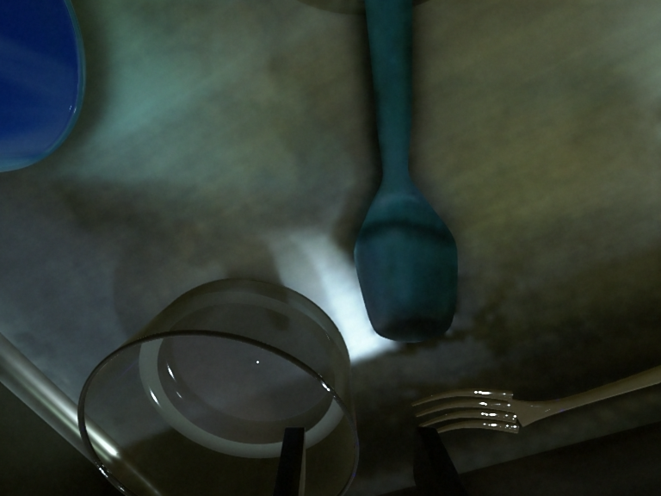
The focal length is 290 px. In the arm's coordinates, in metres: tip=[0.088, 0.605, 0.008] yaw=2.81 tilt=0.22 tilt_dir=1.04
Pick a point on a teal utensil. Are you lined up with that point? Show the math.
Teal utensil: at (408, 307)
Going straight down, the gripper lands at: (355, 361)
Offset right in the image: about 0.023 m
Offset up in the image: about 0.035 m
Image right, in the arm's axes = (cos(yaw), sin(yaw)) = (cos(2.81), sin(2.81)) = (-0.946, 0.326)
Image up, in the arm's axes = (-sin(yaw), cos(yaw)) = (-0.326, -0.946)
Move = offset right * image right + offset up * image up = 0.023 * (-0.946, 0.326) + 0.035 * (-0.326, -0.946) = (-0.033, -0.026) m
New position = tip + move = (0.088, 0.605) + (-0.033, -0.026) = (0.055, 0.579) m
Distance to move = sqrt((-0.033)^2 + (-0.026)^2) = 0.042 m
Lined up (within 0.02 m)? 0.042 >= 0.02, so no
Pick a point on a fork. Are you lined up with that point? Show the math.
Fork: at (634, 381)
Going straight down, the gripper lands at: (355, 361)
Offset right in the image: about 0.127 m
Offset up in the image: about 0.003 m
Image right, in the arm's axes = (cos(yaw), sin(yaw)) = (cos(2.81), sin(2.81)) = (-0.946, 0.326)
Image up, in the arm's axes = (-sin(yaw), cos(yaw)) = (-0.326, -0.946)
Move = offset right * image right + offset up * image up = 0.127 * (-0.946, 0.326) + 0.003 * (-0.326, -0.946) = (-0.121, 0.039) m
New position = tip + move = (0.088, 0.605) + (-0.121, 0.039) = (-0.033, 0.644) m
Distance to move = sqrt((-0.121)^2 + 0.039^2) = 0.127 m
Lined up (within 0.02 m)? 0.127 >= 0.02, so no
